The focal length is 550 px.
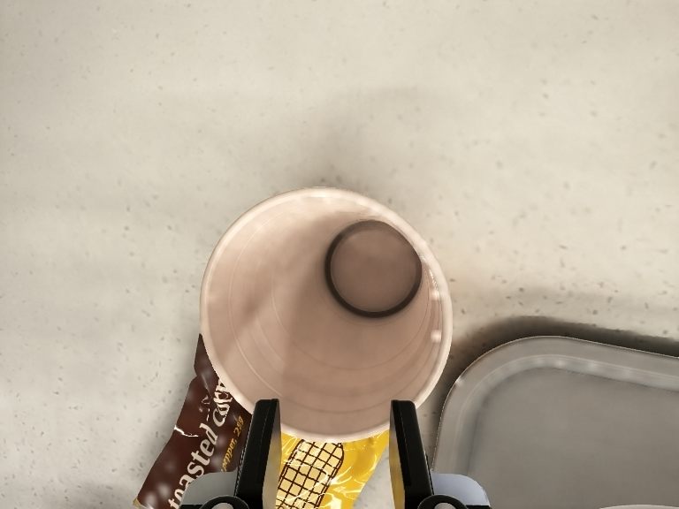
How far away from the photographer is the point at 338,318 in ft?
0.97

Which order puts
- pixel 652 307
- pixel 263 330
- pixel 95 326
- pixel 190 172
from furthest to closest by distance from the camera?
pixel 95 326, pixel 190 172, pixel 652 307, pixel 263 330

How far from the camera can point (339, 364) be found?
0.813ft

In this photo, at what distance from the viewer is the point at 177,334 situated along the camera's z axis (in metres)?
0.34

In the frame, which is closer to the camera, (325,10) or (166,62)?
(325,10)

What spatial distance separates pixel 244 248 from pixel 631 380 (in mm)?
207

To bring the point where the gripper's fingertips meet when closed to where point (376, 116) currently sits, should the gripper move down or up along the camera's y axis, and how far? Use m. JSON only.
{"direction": "up", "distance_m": 0.126}

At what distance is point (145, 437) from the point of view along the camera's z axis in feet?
1.15

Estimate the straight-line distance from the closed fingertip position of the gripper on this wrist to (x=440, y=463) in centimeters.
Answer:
15.3

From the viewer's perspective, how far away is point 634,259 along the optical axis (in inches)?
10.89

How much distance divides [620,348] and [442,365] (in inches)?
5.19

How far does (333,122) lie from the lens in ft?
0.99

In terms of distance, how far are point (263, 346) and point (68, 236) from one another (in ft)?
0.62

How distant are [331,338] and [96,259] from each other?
0.17 meters

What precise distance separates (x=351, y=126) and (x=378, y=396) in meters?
0.15

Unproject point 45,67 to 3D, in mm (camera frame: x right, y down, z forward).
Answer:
(-181, -115, 336)

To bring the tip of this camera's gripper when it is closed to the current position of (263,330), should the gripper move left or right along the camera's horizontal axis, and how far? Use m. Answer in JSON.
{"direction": "left", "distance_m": 0.031}

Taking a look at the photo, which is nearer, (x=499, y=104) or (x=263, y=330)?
(x=263, y=330)

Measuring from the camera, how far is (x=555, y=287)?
0.940 feet

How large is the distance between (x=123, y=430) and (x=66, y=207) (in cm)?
14.8

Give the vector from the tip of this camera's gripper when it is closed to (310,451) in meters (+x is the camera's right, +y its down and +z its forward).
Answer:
(-0.015, 0.059, 0.143)

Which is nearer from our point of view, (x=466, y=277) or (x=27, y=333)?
(x=466, y=277)

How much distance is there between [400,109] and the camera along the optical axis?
293 mm

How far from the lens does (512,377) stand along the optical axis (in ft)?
0.96

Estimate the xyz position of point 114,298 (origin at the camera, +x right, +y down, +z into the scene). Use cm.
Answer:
(-14.2, 2.8, 34.4)

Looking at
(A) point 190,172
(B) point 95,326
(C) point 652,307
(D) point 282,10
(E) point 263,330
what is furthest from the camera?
(B) point 95,326

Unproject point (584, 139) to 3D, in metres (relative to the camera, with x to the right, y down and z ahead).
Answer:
(0.124, -0.058, 0.275)
